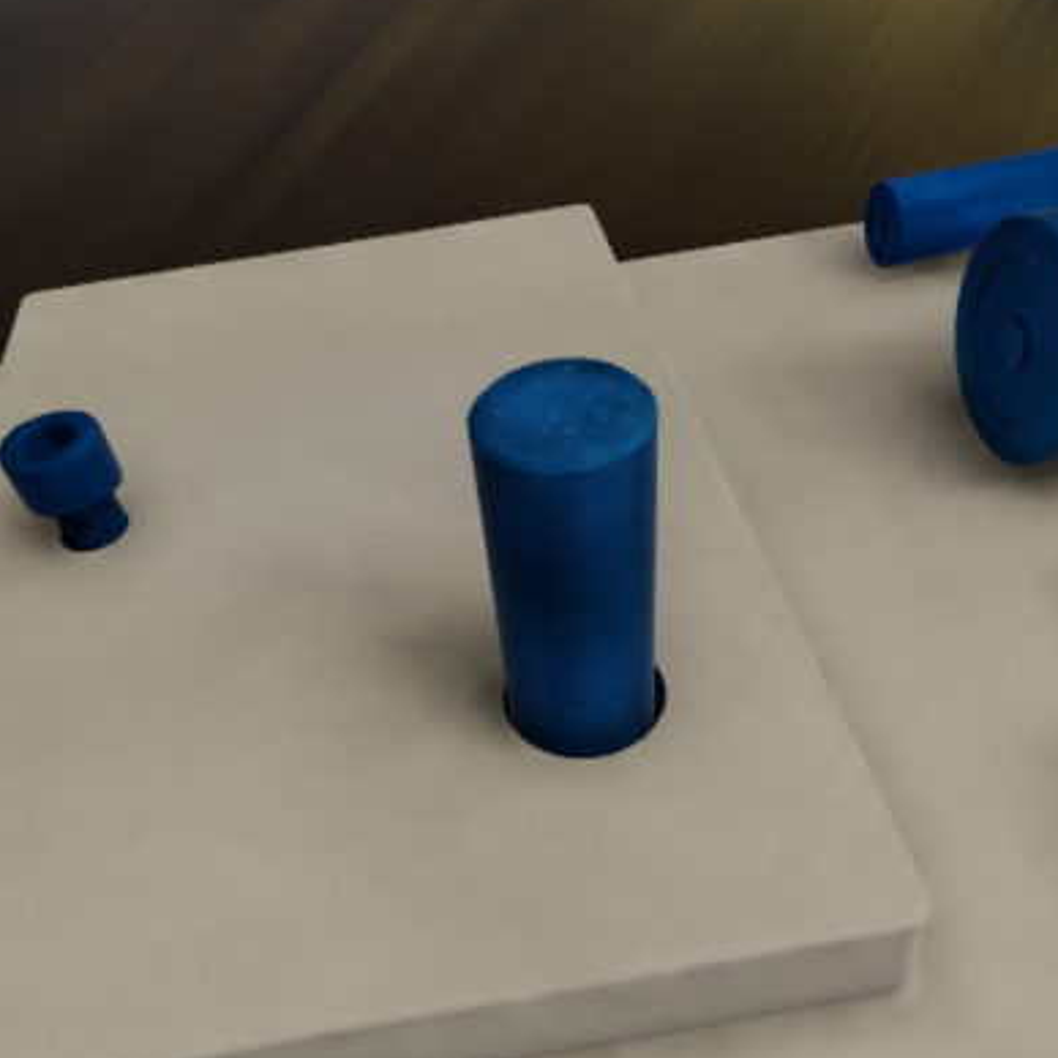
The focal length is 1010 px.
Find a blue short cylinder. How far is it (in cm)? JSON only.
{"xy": [590, 612], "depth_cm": 8.8}
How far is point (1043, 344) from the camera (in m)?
0.13
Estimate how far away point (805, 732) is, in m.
0.10
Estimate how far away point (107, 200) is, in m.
0.26
